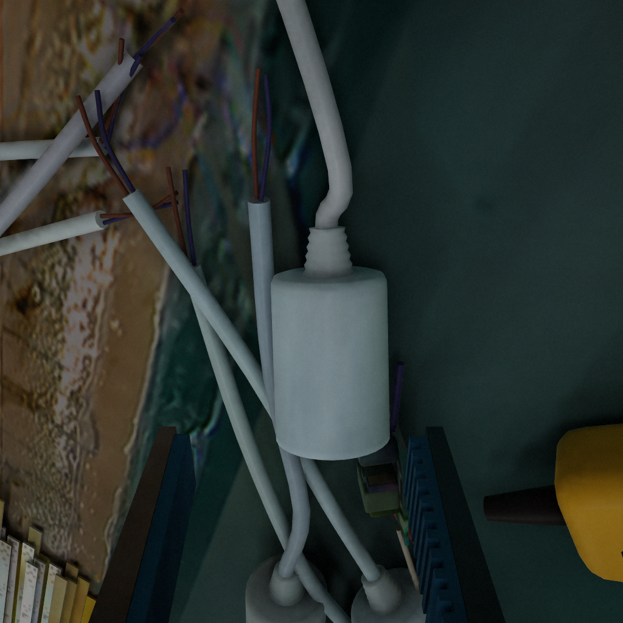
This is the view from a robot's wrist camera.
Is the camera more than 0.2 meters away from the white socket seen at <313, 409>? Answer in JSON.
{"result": false}
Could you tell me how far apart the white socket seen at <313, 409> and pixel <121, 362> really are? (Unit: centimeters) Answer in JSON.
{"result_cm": 9.3}
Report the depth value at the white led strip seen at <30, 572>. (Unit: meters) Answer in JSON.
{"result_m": 0.299}
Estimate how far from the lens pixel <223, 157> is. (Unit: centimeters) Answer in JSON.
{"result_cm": 16.0}
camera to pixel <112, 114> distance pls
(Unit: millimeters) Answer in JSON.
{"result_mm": 159}
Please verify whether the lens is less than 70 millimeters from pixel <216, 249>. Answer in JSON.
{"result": false}
